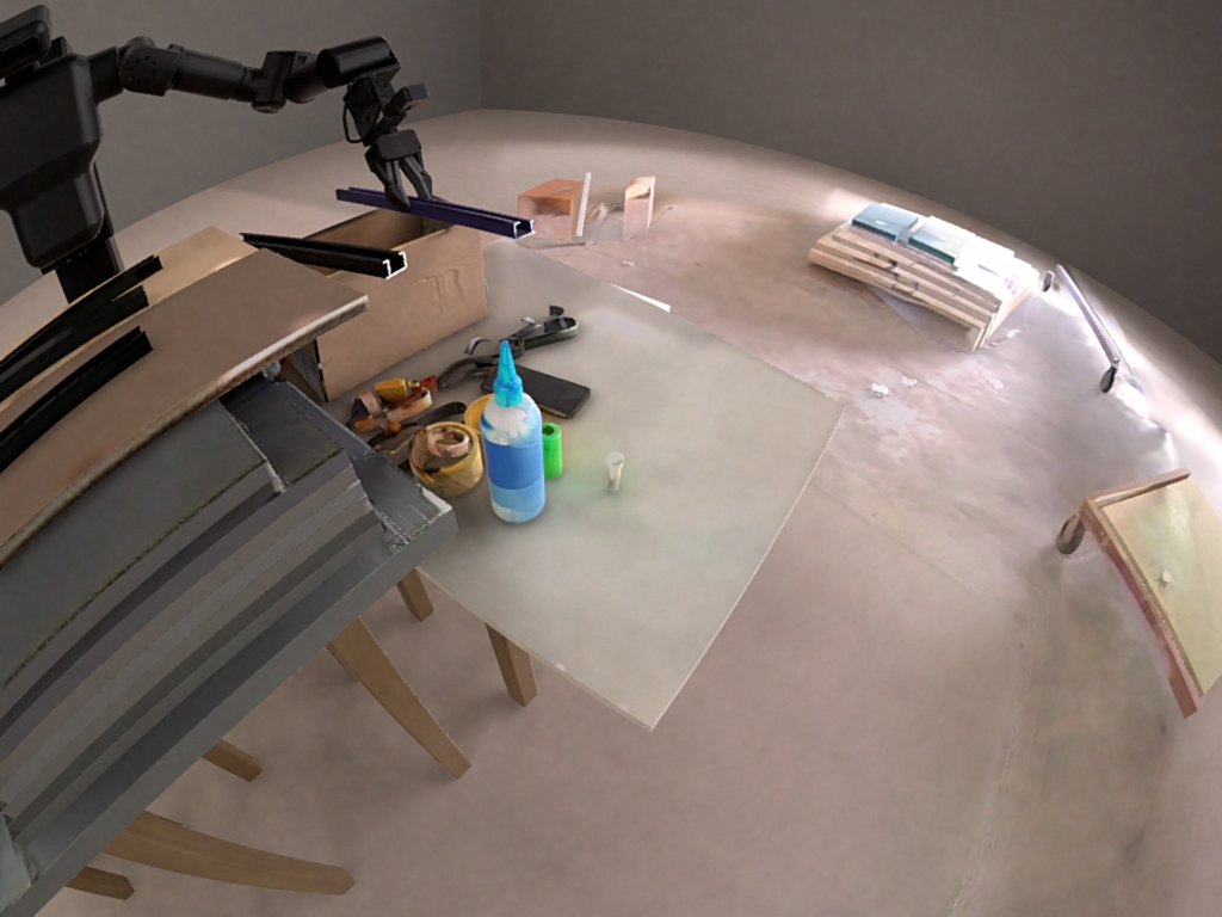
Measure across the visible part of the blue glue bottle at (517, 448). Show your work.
Physical size ≈ 5.9 cm
Opposite edges: (484, 453), (542, 445)
Size in the image = √((542 − 484)² + (453 − 445)²) = 59 px
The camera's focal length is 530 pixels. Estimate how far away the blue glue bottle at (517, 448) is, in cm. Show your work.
Distance = focal length × physical size ÷ size in the image = 530 × 5.9 ÷ 59 = 53.0 cm
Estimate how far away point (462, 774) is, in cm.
96.5
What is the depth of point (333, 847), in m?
0.804
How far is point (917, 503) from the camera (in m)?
1.606
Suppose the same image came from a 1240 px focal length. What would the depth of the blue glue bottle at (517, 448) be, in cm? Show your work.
Distance = focal length × physical size ÷ size in the image = 1240 × 5.9 ÷ 59 = 124.0 cm
